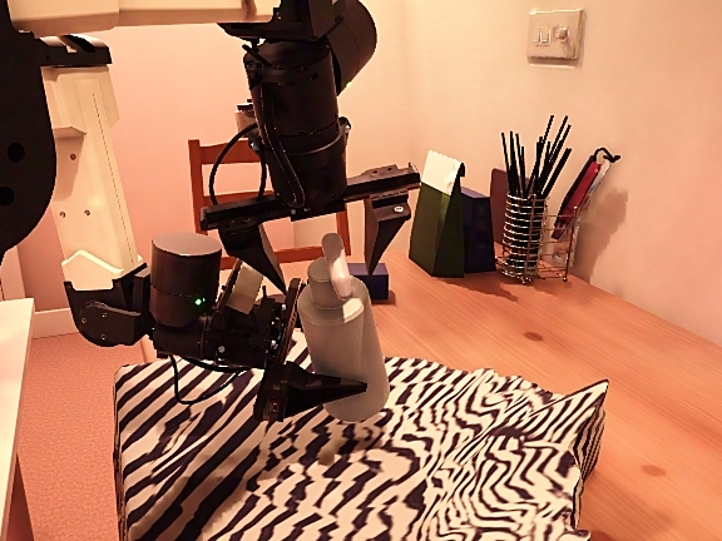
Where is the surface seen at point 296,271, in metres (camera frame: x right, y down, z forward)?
(-0.119, 0.001, 1.165)

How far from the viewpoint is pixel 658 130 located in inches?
37.73

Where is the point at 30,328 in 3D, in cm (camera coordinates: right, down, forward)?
(-46.1, 8.1, 89.7)

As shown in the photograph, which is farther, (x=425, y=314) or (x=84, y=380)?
(x=84, y=380)

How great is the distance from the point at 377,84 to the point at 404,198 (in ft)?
4.807

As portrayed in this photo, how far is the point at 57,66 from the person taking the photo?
1.687 ft

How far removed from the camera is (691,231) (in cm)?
92.4

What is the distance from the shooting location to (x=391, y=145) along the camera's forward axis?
1.828 meters

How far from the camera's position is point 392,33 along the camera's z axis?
174.0 centimetres

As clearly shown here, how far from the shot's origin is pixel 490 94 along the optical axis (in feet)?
4.438

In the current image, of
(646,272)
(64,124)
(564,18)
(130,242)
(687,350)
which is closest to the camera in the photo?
(64,124)

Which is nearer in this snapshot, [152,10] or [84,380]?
[152,10]

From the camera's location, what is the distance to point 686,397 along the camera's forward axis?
75.8 cm

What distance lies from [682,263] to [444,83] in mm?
785

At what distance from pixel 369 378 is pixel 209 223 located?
0.712 ft

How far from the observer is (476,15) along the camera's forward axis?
4.483 ft

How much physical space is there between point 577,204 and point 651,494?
62.6 cm
